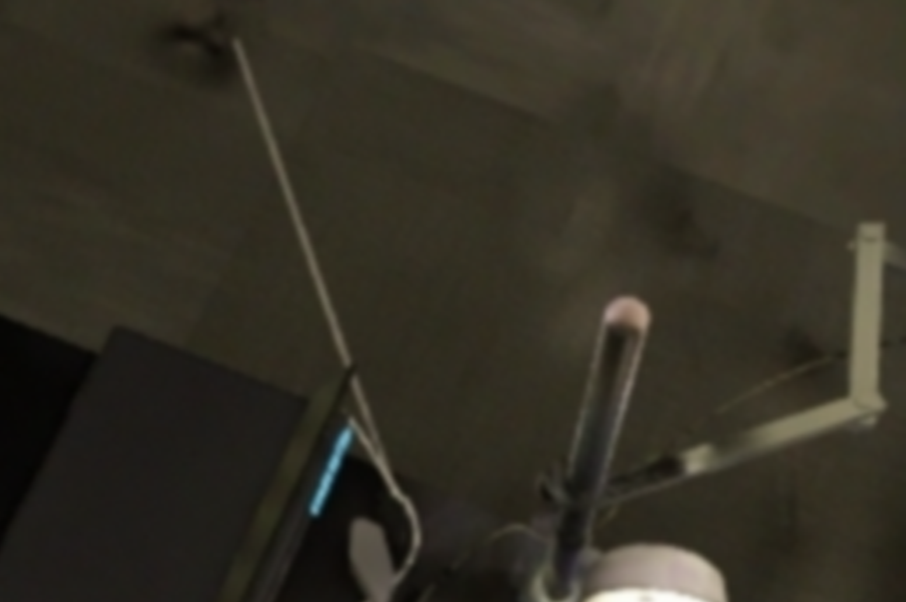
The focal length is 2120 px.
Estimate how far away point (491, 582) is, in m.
2.218
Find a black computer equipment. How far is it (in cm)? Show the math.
Location: (155, 561)
Edge pixels: (52, 444), (293, 559)
Size in pixels = √((293 - 52)² + (559 - 444)²) = 267 px
Real size ≈ 28.4 cm
Distance = focal length × real size / size in pixels = 2120 × 28.4 / 267 = 225.5 cm
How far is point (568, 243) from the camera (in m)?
3.451
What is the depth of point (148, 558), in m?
2.176
